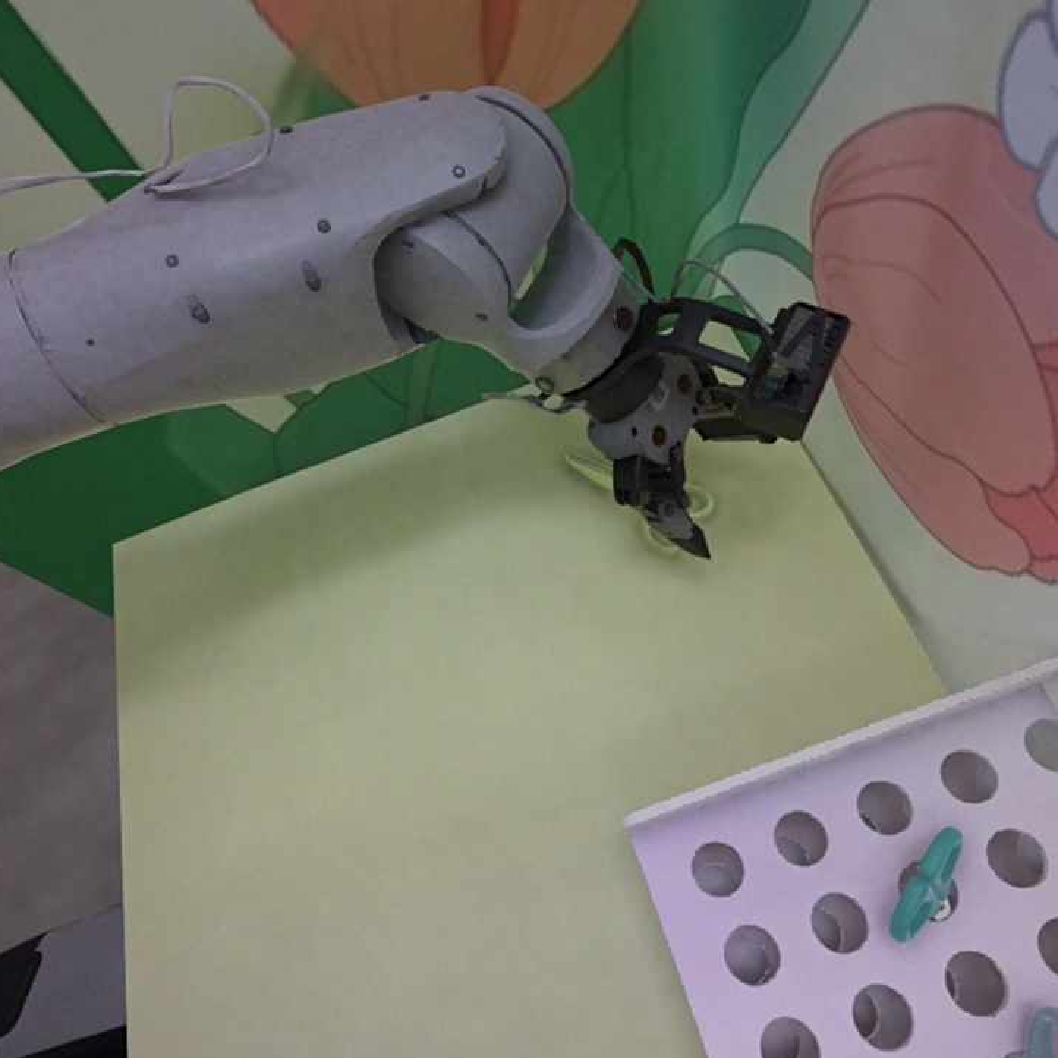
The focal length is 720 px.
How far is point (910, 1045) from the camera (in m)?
0.313
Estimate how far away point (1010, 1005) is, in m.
0.313
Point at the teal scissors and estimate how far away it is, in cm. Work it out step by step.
Pixel: (925, 899)
Edge pixels: (903, 943), (962, 836)
Span in the image = sqrt((962 - 903)^2 + (943 - 836)^2) = 122 px
True span: about 5.3 cm
Distance from the camera = focal length * true span / span in the image = 720 * 5.3 / 122 = 31.3 cm
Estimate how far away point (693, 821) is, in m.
0.368
